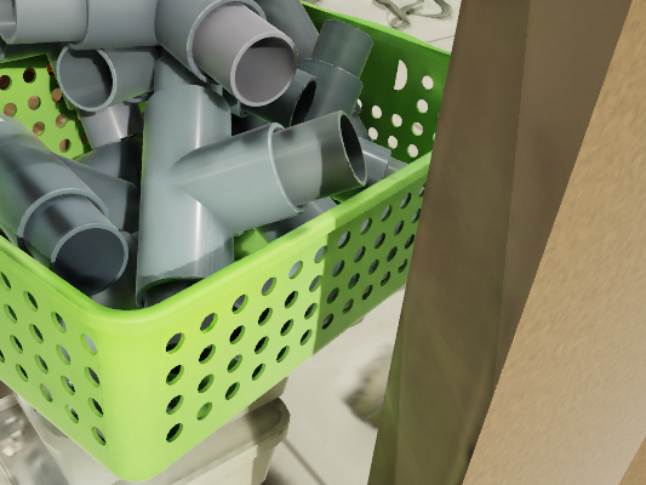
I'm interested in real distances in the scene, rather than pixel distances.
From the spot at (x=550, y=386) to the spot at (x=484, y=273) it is 0.062 m.
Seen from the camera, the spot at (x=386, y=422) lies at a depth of 0.280 m.
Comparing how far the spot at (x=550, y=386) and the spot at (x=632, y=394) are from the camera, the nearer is the spot at (x=550, y=386).
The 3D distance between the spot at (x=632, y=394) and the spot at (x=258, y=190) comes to 0.176 m.
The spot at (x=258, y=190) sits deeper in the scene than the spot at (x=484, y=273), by 0.099 m.
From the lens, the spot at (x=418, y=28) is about 1.250 m away.
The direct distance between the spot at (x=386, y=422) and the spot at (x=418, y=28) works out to 1.056 m.
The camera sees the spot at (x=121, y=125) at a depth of 0.401 m.
